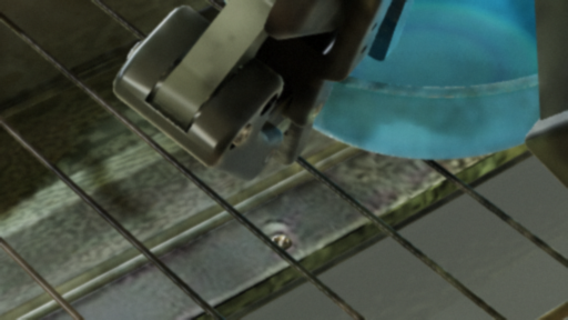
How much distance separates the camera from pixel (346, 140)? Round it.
20in
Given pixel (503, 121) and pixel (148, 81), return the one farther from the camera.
pixel (503, 121)
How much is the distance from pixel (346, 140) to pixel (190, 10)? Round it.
5in
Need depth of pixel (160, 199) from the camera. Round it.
24in
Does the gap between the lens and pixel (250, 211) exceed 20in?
yep
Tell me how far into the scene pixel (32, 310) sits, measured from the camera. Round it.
23in
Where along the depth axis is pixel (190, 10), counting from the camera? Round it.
15in
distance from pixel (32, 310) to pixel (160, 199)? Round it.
2in
